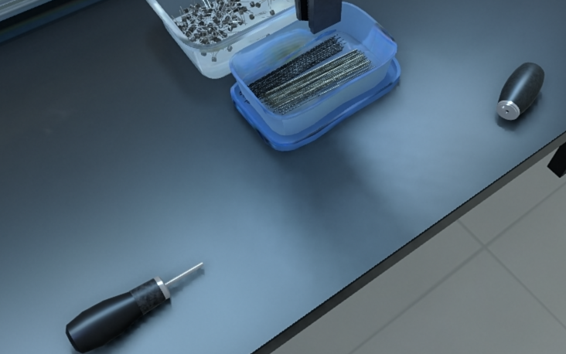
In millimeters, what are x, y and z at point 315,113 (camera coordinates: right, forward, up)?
(25, 425, 49)

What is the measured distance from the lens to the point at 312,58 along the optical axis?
0.47m

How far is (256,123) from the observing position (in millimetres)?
438

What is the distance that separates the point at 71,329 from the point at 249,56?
24.0 cm

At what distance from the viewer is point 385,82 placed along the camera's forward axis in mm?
461

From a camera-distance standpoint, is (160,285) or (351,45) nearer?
(160,285)

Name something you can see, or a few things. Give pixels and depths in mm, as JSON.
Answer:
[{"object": "black tool handle", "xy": [78, 331], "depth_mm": 342}, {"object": "black barrel-shaped cylinder", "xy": [528, 90], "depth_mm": 421}]

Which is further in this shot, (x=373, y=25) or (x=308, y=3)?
(x=373, y=25)

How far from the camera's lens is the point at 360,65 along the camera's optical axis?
462 mm

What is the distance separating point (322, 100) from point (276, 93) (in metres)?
0.06

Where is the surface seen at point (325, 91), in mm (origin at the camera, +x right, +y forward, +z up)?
(35, 457, 70)

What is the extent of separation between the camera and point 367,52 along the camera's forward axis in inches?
18.75

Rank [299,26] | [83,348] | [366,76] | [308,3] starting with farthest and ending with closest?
[299,26]
[366,76]
[308,3]
[83,348]

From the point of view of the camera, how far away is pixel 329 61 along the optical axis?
474 mm

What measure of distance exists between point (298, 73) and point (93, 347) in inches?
10.12

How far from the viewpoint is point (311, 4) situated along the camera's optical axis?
0.37 m

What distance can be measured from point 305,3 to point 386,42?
0.09 m

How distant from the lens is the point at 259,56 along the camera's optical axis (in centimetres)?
45.9
